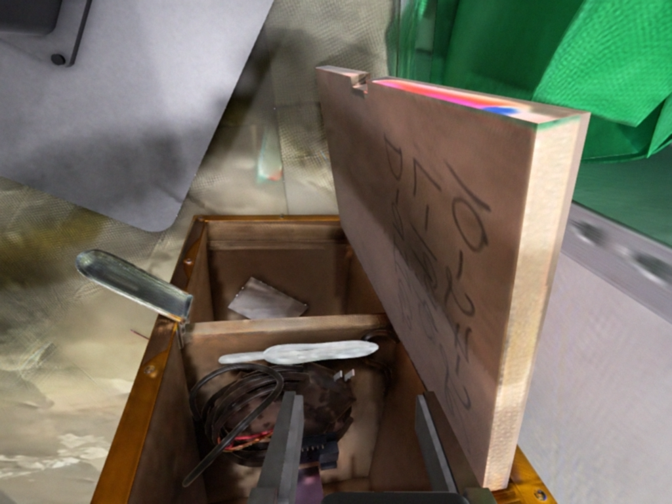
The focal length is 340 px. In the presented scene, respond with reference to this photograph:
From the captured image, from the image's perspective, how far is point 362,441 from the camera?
43.5cm

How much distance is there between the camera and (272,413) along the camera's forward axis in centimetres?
33.0

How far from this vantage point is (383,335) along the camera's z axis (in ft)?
1.101

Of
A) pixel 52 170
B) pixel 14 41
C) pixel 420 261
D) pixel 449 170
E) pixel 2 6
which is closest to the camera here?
pixel 449 170

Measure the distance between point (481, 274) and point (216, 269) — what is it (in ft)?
1.388

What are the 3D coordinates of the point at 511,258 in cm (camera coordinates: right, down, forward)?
(5.8, 0.2, 11.5)

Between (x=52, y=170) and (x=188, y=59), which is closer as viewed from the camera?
(x=188, y=59)

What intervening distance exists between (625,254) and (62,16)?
48.7 centimetres

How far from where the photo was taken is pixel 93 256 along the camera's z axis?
0.883ft

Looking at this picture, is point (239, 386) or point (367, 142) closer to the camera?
point (367, 142)

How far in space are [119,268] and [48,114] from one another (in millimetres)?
226

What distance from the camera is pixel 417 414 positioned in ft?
0.431

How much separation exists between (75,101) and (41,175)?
0.098 metres

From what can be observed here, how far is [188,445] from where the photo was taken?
1.078 ft

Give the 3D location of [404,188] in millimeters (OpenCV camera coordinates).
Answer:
(40, -37, 200)

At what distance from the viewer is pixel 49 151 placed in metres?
0.386

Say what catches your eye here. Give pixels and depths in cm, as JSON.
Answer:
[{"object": "black electronic component", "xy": [324, 445], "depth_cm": 34.4}, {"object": "grey rectangular sheet", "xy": [263, 296], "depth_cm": 52.6}]

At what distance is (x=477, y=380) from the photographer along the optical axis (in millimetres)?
164
